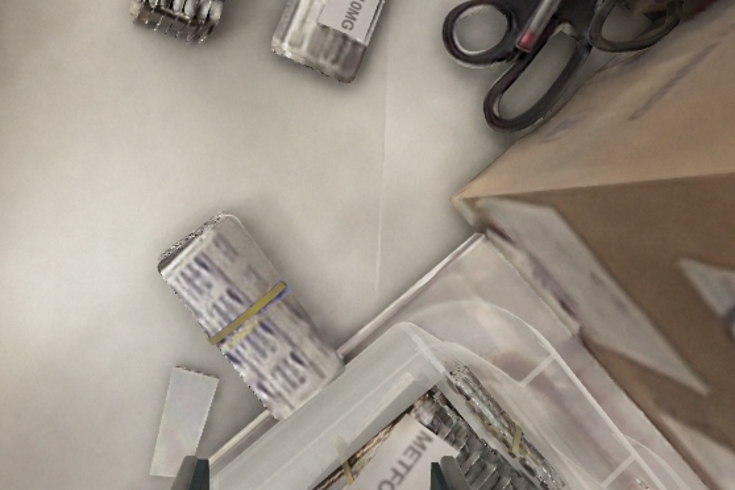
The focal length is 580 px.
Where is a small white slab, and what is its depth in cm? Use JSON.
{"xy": [185, 402], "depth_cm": 29.9}
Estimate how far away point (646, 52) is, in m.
0.273
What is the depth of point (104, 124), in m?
0.299
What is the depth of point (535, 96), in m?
0.316
